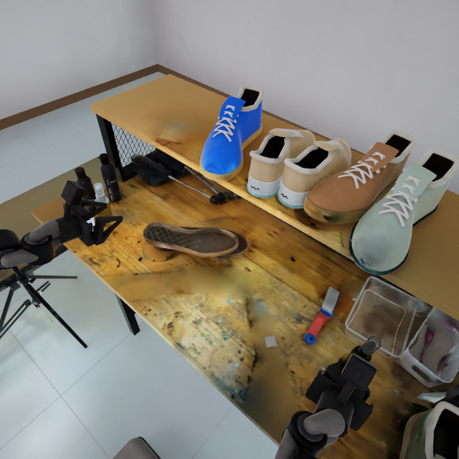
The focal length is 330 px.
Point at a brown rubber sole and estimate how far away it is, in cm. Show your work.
Pixel: (201, 241)
Edges: (143, 235), (238, 245)
Size in pixels = √((238 − 143)² + (245 − 235)²) = 96 px
Real size ≈ 25.9 cm
Distance = focal length × real size ÷ size in pixels = 330 × 25.9 ÷ 96 = 89.0 cm
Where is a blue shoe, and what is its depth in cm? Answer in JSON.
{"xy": [229, 130], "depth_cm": 70.5}
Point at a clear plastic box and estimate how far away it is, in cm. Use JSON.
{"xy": [371, 315], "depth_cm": 79.5}
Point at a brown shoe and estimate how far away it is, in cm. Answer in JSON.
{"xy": [353, 193], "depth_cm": 58.6}
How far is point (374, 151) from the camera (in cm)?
60.6
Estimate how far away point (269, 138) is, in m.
0.674
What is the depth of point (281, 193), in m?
0.652
